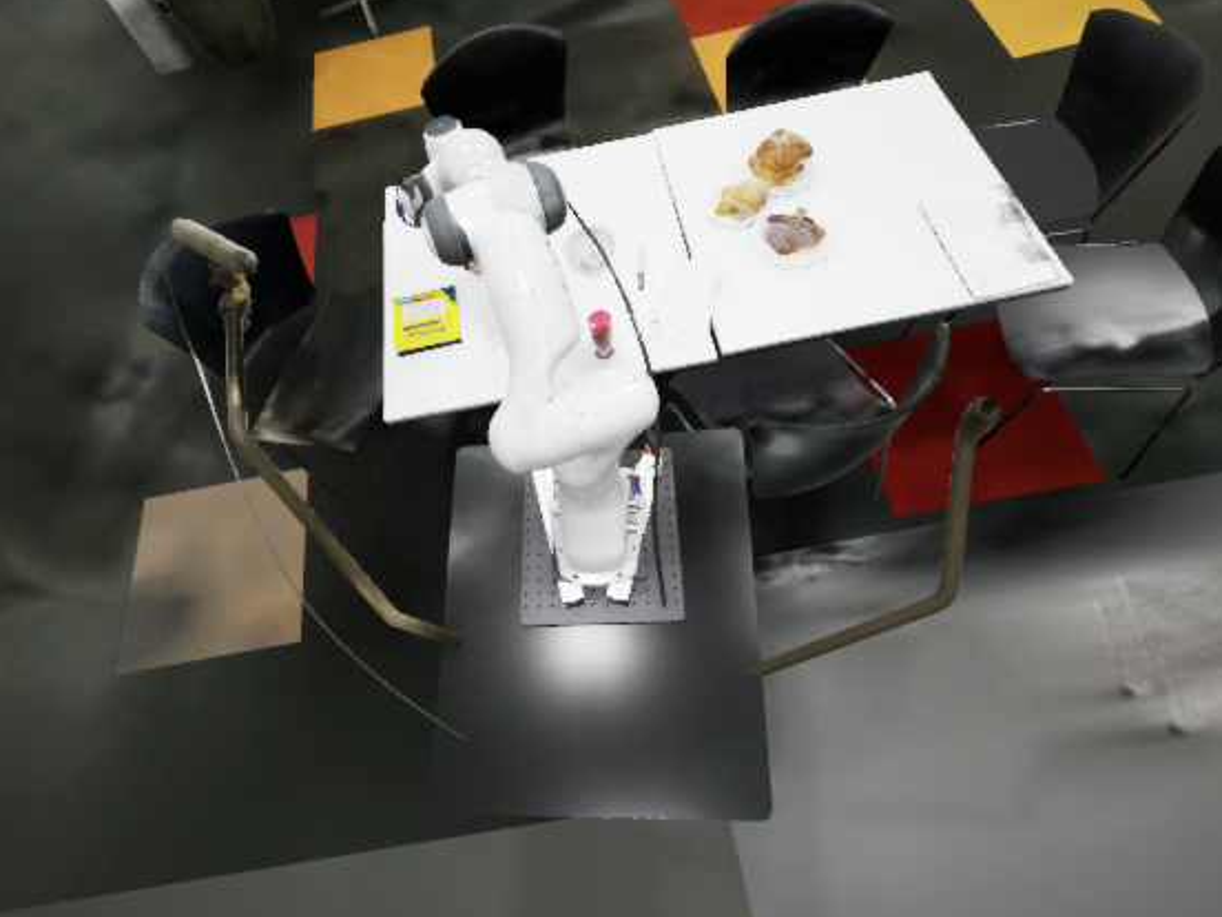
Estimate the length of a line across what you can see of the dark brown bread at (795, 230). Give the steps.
Real size ≈ 11.9 cm
Edge pixels: (764, 239), (816, 224)
Apparent size = √((816 - 764)² + (239 - 224)²) = 54 px
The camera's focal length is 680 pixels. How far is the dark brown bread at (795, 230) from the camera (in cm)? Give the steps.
Depth = focal length · real size / apparent size = 680 · 11.9 / 54 = 149.9 cm
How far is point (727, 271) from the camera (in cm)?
159.6
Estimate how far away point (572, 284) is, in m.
1.65
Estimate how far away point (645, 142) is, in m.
1.83
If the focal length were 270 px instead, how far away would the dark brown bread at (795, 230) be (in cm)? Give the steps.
Depth = focal length · real size / apparent size = 270 · 11.9 / 54 = 59.5 cm
